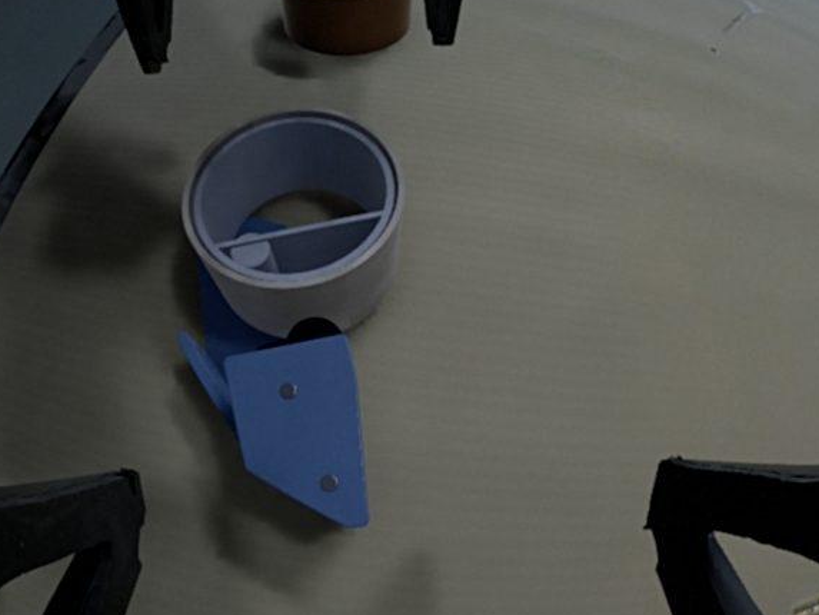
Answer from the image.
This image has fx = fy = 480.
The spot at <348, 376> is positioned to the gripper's left.
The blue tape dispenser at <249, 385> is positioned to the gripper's left.
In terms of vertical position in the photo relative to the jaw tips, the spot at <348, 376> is further up.
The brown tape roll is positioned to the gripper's left.
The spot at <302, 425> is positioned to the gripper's left.
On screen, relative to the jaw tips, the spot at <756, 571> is lower.
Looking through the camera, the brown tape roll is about 26 centimetres away.
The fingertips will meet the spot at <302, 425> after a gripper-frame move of 2 centimetres to the left, 1 centimetre down and 6 centimetres forward.
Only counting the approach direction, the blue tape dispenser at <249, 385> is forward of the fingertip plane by 6 centimetres.
